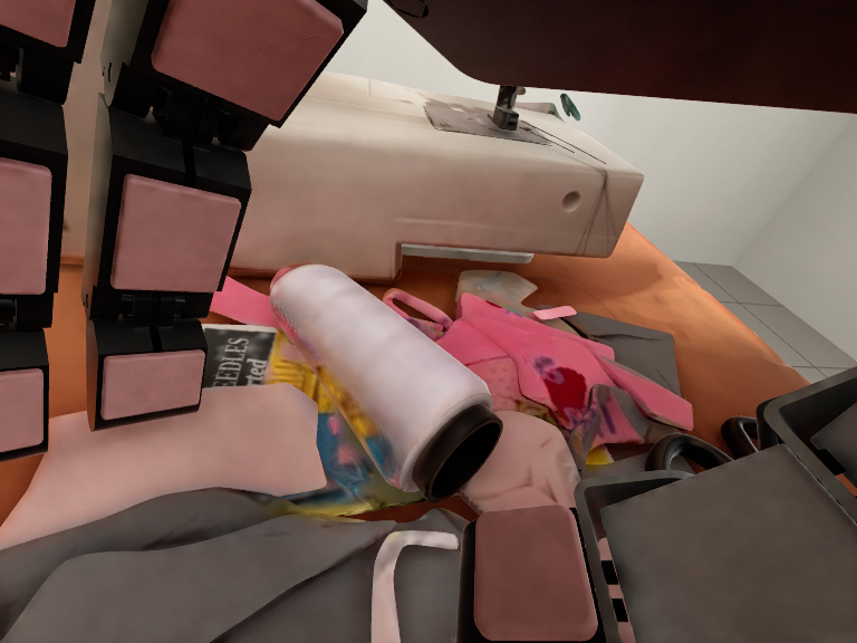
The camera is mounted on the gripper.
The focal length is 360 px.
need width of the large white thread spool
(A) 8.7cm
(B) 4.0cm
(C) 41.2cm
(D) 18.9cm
B
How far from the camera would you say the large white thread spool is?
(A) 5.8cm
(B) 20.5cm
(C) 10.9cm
C
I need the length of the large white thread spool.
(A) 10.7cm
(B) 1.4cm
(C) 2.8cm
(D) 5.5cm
A
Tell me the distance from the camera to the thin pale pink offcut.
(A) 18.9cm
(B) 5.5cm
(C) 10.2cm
C
